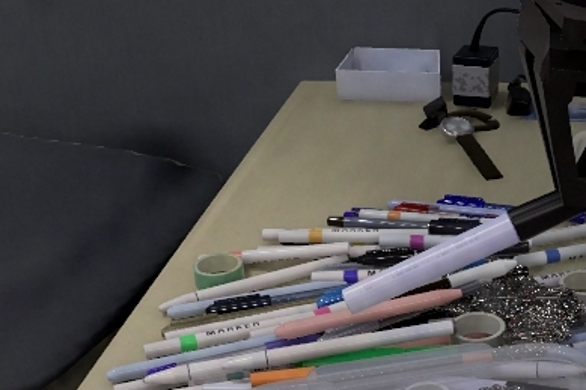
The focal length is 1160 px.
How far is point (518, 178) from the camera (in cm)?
119.8
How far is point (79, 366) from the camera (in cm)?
153.0
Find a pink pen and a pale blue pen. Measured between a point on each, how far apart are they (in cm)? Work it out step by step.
Pink pen: at (288, 329), depth ≈ 88.7 cm
Pale blue pen: at (130, 369), depth ≈ 87.3 cm
Offset across the image ≈ 12.1 cm
Depth offset = 88.7 - 87.3 = 1.4 cm
Straight-line distance = √(offset across the image² + depth offset²) = √(12.1² + 1.4²) = 12.2 cm
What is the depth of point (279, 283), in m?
1.009
